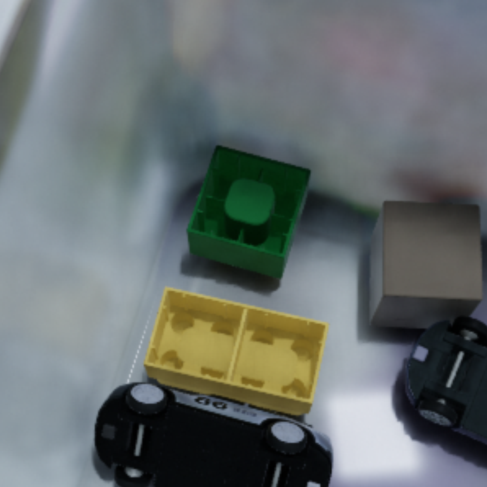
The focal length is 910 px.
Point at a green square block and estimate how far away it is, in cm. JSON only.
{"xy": [254, 224], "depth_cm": 24.7}
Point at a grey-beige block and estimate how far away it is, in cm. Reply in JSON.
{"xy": [414, 250], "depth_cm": 23.6}
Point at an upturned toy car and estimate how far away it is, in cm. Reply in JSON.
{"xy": [280, 474], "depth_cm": 23.1}
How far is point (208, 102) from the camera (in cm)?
23.9
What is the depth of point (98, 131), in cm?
19.4
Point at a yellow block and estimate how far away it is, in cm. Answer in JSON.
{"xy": [286, 379], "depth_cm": 24.4}
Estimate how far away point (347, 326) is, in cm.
25.8
